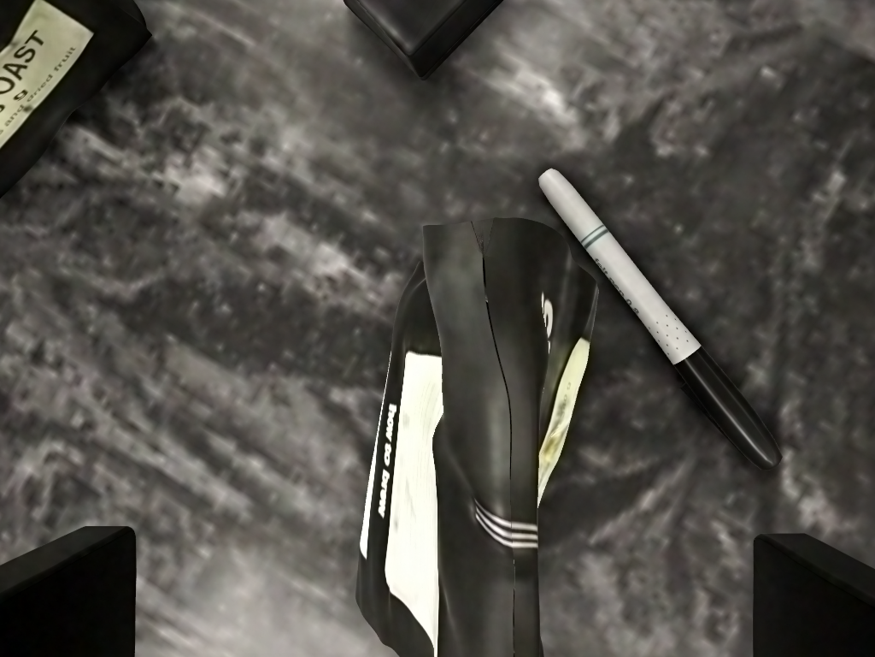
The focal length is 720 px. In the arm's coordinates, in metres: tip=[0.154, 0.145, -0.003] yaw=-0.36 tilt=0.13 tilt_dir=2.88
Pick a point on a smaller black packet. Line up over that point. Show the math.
Smaller black packet: pixel (463, 405)
Going straight down, the gripper lands at: (466, 522)
Error right in the image ≈ 0.000 m
Error up in the image ≈ 0.026 m
Image right, in the arm's axes = (cos(yaw), sin(yaw)) = (cos(-0.36), sin(-0.36)) = (0.936, -0.352)
Image up, in the arm's axes = (-sin(yaw), cos(yaw)) = (0.352, 0.936)
Move = error right × image right + error up × image up = 0.000 × (0.936, -0.352) + 0.026 × (0.352, 0.936) = (0.009, 0.024) m
Target = tip + move = (0.154, 0.145) + (0.009, 0.024) = (0.163, 0.169) m
Length of the move = √(0.009² + 0.024²) = 0.026 m
Lined up before the move (within 0.02 m)? 0.026 ≥ 0.02, so no
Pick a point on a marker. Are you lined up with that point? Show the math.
Marker: pixel (616, 258)
Going straight down, the gripper lands at: (466, 522)
Error right in the image ≈ 0.045 m
Error up in the image ≈ 0.069 m
Image right, in the arm's axes = (cos(yaw), sin(yaw)) = (cos(-0.36), sin(-0.36)) = (0.936, -0.352)
Image up, in the arm's axes = (-sin(yaw), cos(yaw)) = (0.352, 0.936)
Move = error right × image right + error up × image up = 0.045 × (0.936, -0.352) + 0.069 × (0.352, 0.936) = (0.066, 0.049) m
Target = tip + move = (0.154, 0.145) + (0.066, 0.049) = (0.220, 0.194) m
Length of the move = √(0.066² + 0.049²) = 0.082 m
Lined up (within 0.02 m)? 0.082 ≥ 0.02, so no
